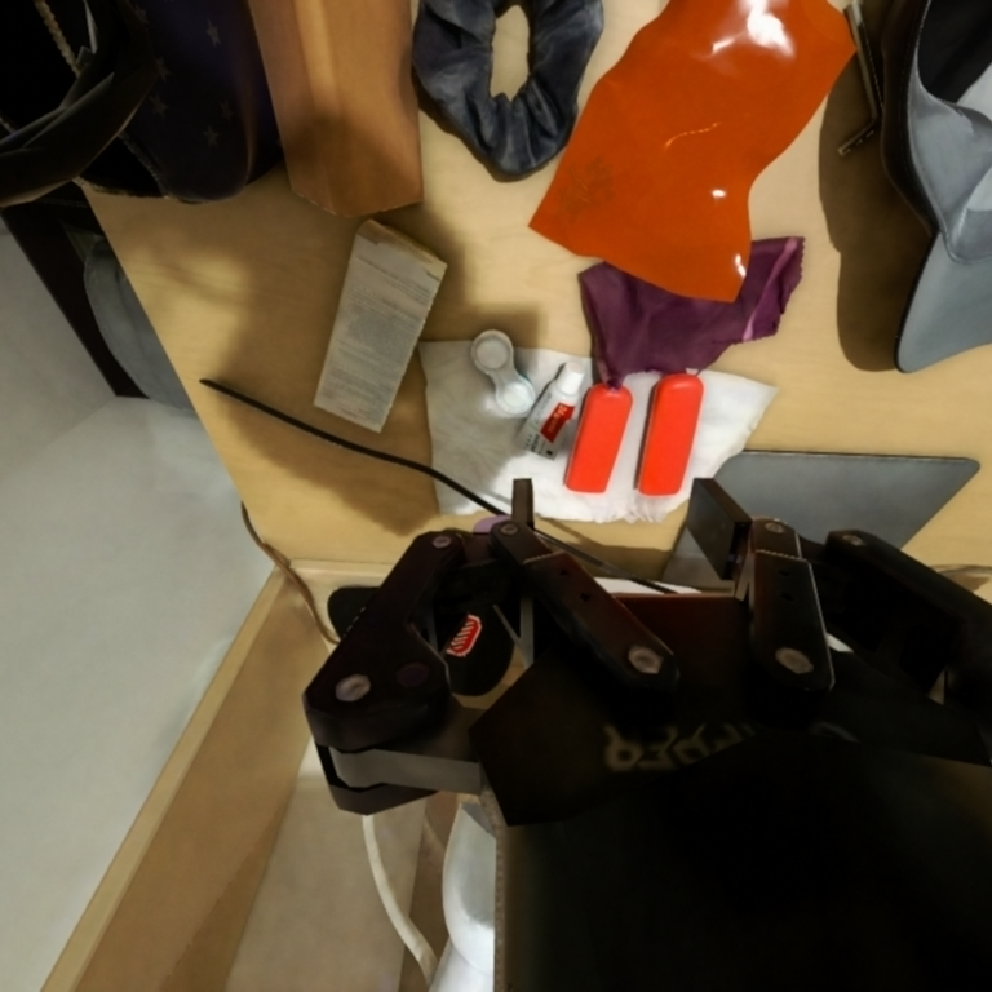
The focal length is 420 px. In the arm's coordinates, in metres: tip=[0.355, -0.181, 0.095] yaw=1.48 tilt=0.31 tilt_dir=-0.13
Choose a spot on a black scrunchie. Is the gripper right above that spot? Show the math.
Black scrunchie: pixel (457, 91)
Where the gripper would land: (573, 320)
Error right in the image ≈ -0.067 m
Error up in the image ≈ 0.120 m
Image right, in the arm's axes = (cos(yaw), sin(yaw)) = (cos(1.48), sin(1.48)) = (0.091, 0.996)
Image up, in the arm's axes = (-sin(yaw), cos(yaw)) = (-0.996, 0.091)
Move = error right · image right + error up · image up = -0.067 · (0.091, 0.996) + 0.120 · (-0.996, 0.091) = (-0.126, -0.056) m
Goal = tip + move = (0.355, -0.181) + (-0.126, -0.056) = (0.229, -0.237) m
Distance to move = √((-0.126)² + (-0.056)²) = 0.138 m
Lined up (within 0.02 m)? 0.138 ≥ 0.02, so no
